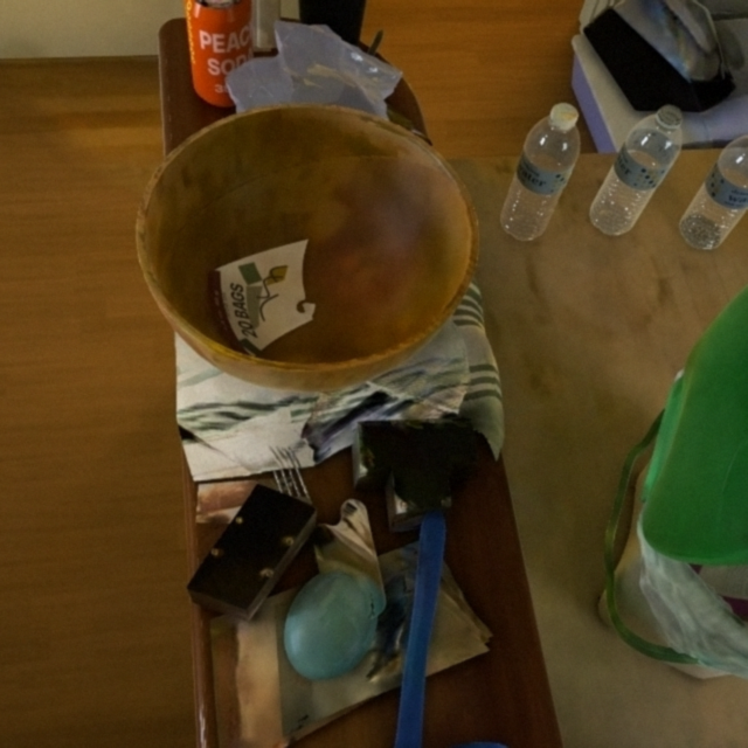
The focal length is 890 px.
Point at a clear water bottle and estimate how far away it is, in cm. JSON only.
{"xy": [539, 168], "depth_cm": 99.2}
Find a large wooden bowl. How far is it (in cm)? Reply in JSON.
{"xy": [309, 233], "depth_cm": 86.3}
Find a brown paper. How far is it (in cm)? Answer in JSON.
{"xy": [276, 717], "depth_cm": 67.4}
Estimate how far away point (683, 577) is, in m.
0.684
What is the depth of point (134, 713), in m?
1.643
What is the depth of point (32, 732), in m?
1.612
